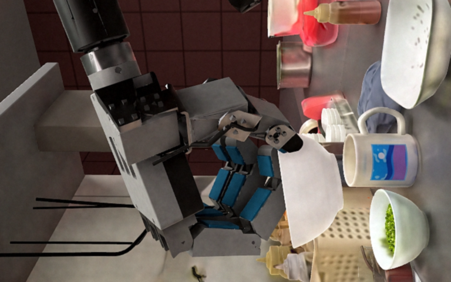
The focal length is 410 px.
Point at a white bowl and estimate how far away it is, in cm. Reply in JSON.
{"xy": [310, 189], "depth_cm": 33.2}
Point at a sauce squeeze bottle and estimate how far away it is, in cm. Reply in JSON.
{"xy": [355, 17], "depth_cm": 75.4}
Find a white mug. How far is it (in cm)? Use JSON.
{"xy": [360, 153], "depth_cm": 59.2}
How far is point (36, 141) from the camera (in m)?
0.887
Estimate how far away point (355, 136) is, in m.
0.613
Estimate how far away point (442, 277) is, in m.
0.519
